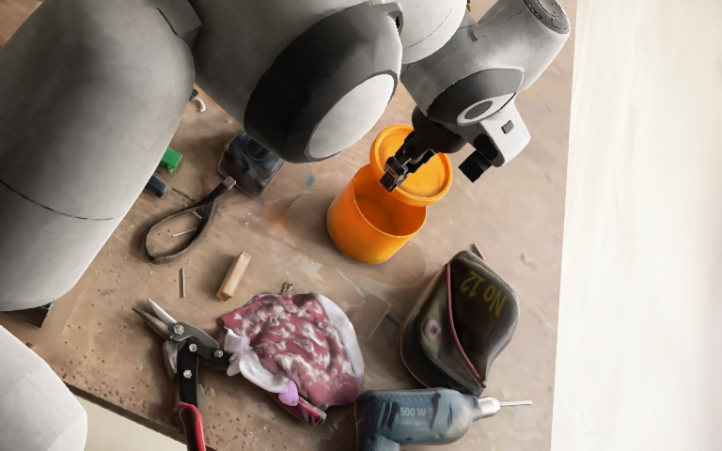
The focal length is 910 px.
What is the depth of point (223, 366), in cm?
105.9
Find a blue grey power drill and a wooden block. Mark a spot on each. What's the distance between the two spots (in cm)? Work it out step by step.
Blue grey power drill: at (375, 414), depth ≈ 108.7 cm
Wooden block: at (243, 260), depth ≈ 114.3 cm
Difference across the image ≈ 24.7 cm
Depth difference = 114.3 - 108.7 = 5.6 cm
Straight-line distance = √(difference across the image² + depth difference²) = √(24.7² + 5.6²) = 25.3 cm
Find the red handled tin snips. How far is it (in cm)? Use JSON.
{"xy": [212, 356], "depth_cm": 105.8}
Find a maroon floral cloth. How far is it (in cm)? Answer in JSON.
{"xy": [308, 346], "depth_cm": 111.7}
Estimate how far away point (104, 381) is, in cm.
101.0
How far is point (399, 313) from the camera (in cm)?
123.8
